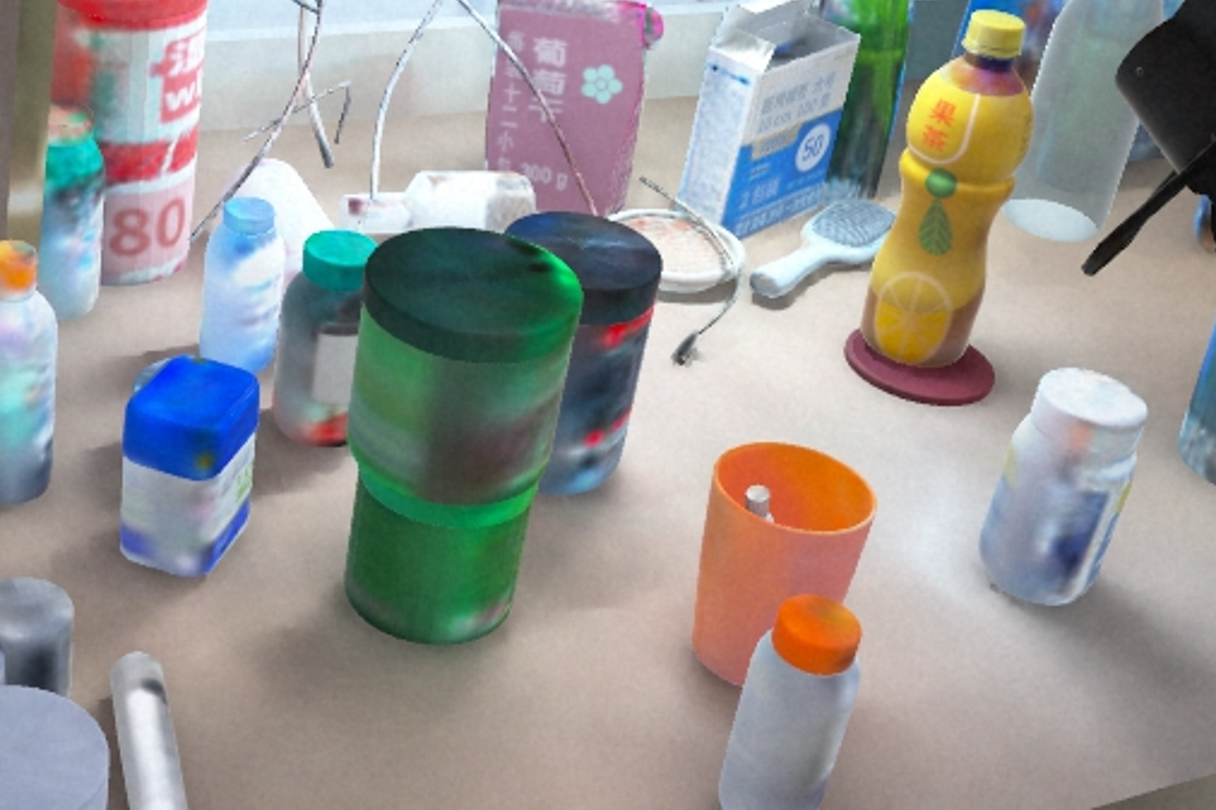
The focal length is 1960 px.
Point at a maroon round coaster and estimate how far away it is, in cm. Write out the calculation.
Pixel: (878, 368)
Edge pixels: (845, 359), (994, 381)
Apparent span = sqrt((994 - 845)^2 + (381 - 359)^2) = 151 px
Real span ≈ 8.8 cm
Distance from the camera = focal length * real span / apparent span = 1960 * 8.8 / 151 = 114.2 cm
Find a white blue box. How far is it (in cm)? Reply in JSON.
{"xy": [784, 49], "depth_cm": 131.4}
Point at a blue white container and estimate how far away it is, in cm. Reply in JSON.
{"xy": [150, 534], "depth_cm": 90.0}
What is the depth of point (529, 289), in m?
0.840
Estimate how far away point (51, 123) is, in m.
1.043
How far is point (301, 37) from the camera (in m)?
1.201
